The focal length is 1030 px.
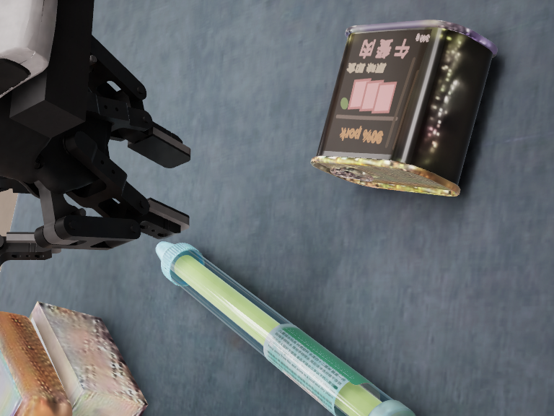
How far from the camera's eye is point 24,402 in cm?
74.4

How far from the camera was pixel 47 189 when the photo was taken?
561 millimetres

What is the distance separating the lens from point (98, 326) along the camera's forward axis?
87.0 cm

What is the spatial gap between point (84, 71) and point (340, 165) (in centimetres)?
19.1

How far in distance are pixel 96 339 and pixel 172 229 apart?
252 mm

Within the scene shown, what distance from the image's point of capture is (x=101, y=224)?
57.3cm

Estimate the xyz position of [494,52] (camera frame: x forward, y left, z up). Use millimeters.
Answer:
(597, -126, 90)

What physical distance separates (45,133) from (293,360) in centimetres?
22.2

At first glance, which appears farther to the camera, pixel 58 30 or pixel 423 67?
pixel 423 67

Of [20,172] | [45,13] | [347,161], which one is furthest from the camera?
[347,161]

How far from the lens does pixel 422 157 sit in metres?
0.574

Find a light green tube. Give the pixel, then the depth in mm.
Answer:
(299,358), 629 mm

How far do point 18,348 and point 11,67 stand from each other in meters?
0.375

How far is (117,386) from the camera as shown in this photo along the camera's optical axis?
31.25 inches

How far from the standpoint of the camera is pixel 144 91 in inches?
25.13

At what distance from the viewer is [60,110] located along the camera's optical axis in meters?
0.480

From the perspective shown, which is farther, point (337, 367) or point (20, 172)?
point (337, 367)

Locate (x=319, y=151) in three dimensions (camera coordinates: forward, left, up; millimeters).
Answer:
(633, -26, 35)
